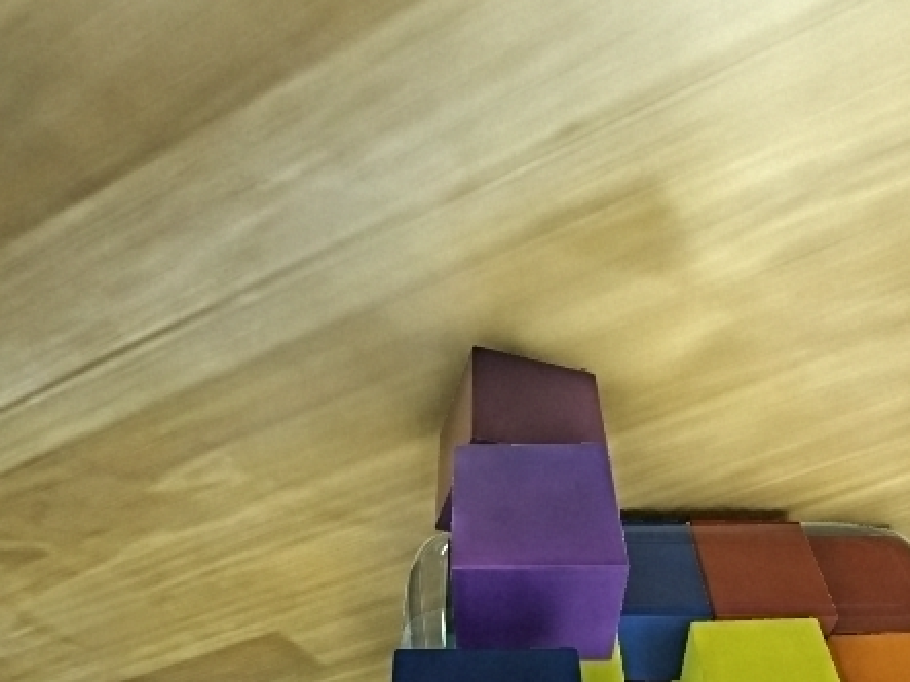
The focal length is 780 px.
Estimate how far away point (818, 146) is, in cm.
12.4
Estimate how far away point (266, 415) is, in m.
0.163
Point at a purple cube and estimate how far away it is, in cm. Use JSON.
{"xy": [504, 547], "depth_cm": 11.3}
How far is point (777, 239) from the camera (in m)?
0.135
